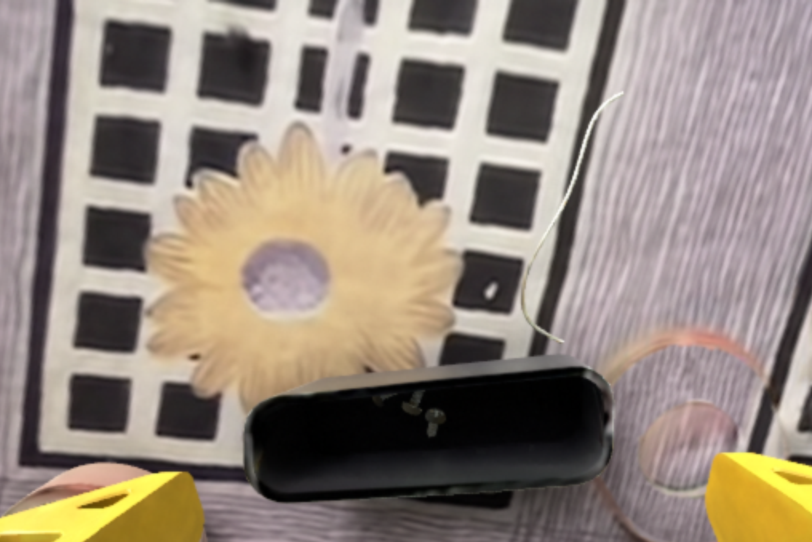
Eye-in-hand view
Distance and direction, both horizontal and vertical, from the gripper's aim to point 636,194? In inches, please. Right by 1.8 inches, then up by 1.6 inches.
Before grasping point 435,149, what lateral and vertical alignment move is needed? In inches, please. Left by 0.1 inches, then up by 2.0 inches.
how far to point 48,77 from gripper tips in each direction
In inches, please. Left by 3.6 inches, then up by 2.6 inches, then forward by 2.2 inches.
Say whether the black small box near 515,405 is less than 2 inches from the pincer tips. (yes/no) Yes.
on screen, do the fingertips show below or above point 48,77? Below.
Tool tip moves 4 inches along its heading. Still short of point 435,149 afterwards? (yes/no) No.
